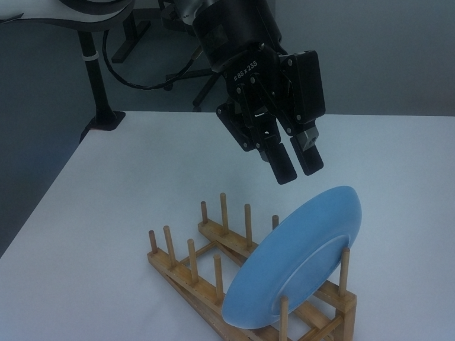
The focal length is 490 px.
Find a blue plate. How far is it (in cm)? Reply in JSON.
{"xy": [305, 263], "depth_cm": 48.4}
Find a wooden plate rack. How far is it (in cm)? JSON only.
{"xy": [186, 279], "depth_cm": 68.1}
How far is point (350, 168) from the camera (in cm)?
92.1
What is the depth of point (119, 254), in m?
0.80
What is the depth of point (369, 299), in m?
0.69
